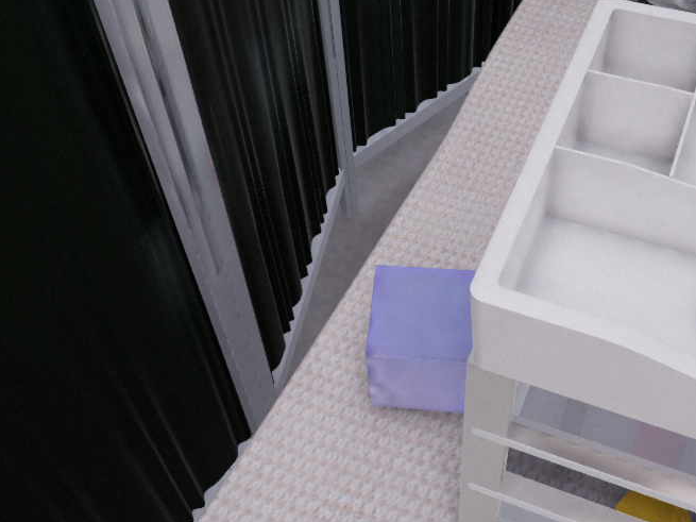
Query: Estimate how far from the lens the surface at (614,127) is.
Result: 44.2 centimetres.
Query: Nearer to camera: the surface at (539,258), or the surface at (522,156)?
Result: The surface at (539,258).
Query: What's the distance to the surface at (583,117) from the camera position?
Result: 44.6 centimetres.
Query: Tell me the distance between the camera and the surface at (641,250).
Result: 41.0 centimetres.
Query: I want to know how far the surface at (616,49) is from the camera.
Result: 47.1 centimetres.
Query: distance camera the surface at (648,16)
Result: 44.8 centimetres.
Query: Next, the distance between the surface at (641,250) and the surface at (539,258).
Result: 4.8 centimetres.
